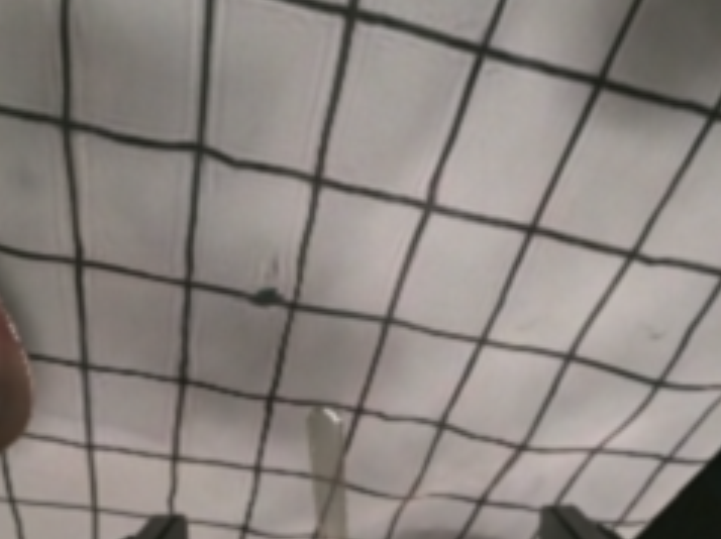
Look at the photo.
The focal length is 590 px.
By my estimate, the surface at <204, 98> is nineteen centimetres from the camera.
As for the surface at <525, 486> and the surface at <707, 301>, the farther away is the surface at <525, 486>.
Measured from the camera, the surface at <416, 334> is twenty-three centimetres away.
The vector from the surface at <292, 392> to the surface at <674, 331> has a length of fifteen centimetres.
The camera's distance to the surface at <674, 331> comes out to twenty-three centimetres.
The depth of the surface at <292, 392> is twenty-four centimetres.
